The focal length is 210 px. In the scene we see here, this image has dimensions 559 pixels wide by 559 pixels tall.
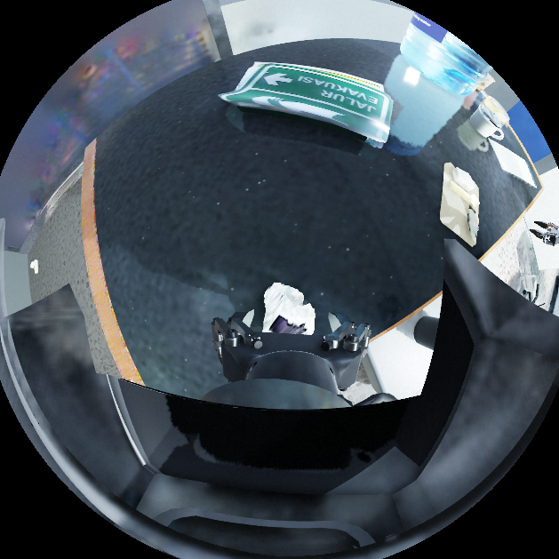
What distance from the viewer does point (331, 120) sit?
0.789ft

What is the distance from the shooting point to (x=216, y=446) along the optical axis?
1.5 cm

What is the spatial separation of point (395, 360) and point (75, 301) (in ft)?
3.044

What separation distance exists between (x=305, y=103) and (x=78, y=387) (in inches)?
16.06

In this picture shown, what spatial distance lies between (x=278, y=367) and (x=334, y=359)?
4.4cm

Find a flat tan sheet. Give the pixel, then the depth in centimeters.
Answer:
(454, 211), 25.1 centimeters

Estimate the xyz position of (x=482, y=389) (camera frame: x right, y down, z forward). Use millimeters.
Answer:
(21, 12, 12)

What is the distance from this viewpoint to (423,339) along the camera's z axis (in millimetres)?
642

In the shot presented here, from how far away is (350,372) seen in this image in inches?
4.48

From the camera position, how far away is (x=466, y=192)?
0.783 ft

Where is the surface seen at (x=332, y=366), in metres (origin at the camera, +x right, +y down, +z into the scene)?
(0.029, 0.048, 0.104)

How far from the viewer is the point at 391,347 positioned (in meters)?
0.720

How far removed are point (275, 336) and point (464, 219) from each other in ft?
1.238

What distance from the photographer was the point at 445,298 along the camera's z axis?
0.53 inches

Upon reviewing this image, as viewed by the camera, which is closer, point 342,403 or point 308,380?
point 342,403

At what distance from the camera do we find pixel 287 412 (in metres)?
0.015

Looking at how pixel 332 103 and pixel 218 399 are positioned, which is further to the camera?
pixel 332 103

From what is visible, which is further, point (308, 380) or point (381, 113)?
point (381, 113)
